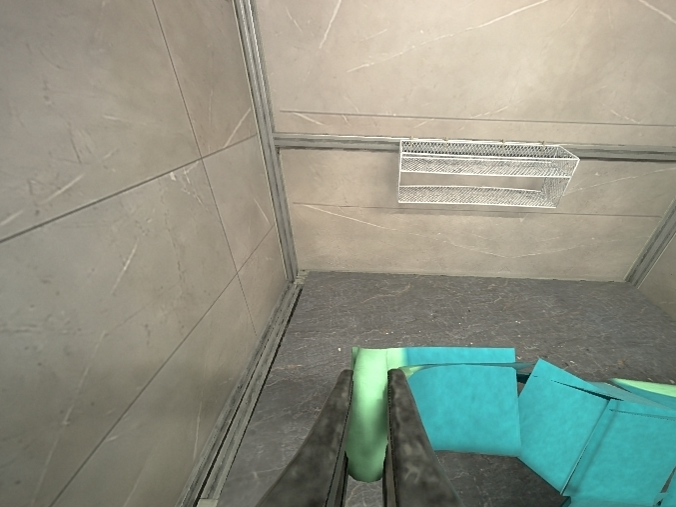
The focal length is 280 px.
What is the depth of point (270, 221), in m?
0.82
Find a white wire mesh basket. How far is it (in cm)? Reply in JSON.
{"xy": [567, 175], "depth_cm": 68.7}
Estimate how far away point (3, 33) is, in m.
0.24
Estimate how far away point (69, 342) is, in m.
0.30
